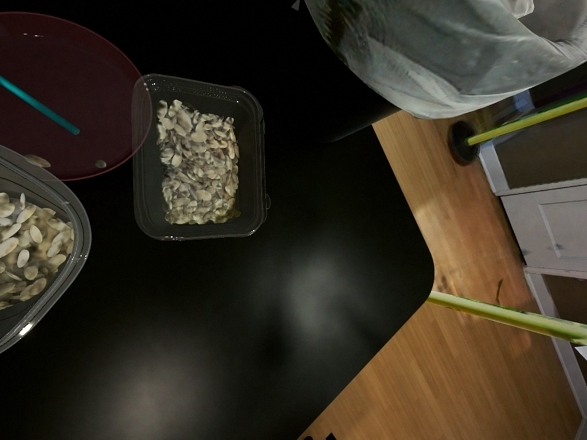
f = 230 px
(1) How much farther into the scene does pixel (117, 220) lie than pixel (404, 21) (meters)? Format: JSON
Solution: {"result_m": 0.137}
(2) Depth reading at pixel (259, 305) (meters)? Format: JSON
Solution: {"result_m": 0.336}
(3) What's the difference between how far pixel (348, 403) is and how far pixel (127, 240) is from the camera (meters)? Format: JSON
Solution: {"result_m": 0.927}
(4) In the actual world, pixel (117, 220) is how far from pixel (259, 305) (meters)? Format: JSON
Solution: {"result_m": 0.217}
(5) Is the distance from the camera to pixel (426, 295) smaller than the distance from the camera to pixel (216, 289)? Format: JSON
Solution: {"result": false}
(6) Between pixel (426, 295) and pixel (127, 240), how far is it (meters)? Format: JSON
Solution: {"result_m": 0.539}
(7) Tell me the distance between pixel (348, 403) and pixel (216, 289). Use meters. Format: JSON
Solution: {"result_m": 1.318}
